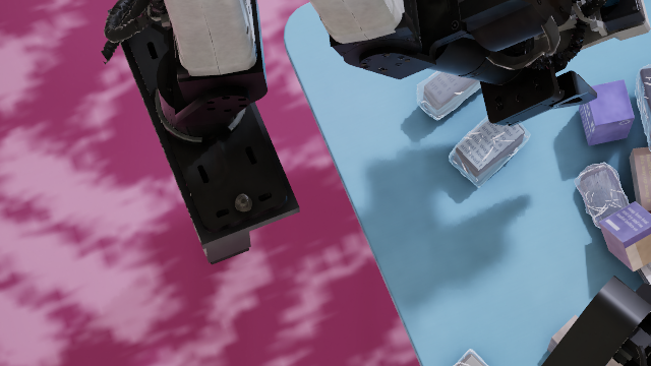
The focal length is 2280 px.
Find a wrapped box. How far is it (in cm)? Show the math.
Position in the image: (485, 158)
Endpoints: (473, 129), (505, 163)
Size in pixels = √((505 - 473)² + (163 - 129)²) = 47 px
Real size ≈ 4.0 cm
Depth = focal length · real size / size in pixels = 2280 · 4.0 / 47 = 194.0 cm
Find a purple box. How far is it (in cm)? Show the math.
Position in the image: (636, 240)
Endpoints: (617, 210), (647, 263)
Size in pixels = √((647 - 617)² + (263 - 210)²) = 61 px
Real size ≈ 5.2 cm
Depth = focal length · real size / size in pixels = 2280 · 5.2 / 61 = 194.4 cm
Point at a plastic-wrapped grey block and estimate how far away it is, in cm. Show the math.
Position in the image: (603, 180)
Endpoints: (584, 201), (621, 186)
Size in pixels = √((621 - 584)² + (201 - 186)²) = 40 px
Real size ≈ 3.3 cm
Depth = focal length · real size / size in pixels = 2280 · 3.3 / 40 = 188.1 cm
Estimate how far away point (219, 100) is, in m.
1.65
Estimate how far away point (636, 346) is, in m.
1.29
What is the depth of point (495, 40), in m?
1.64
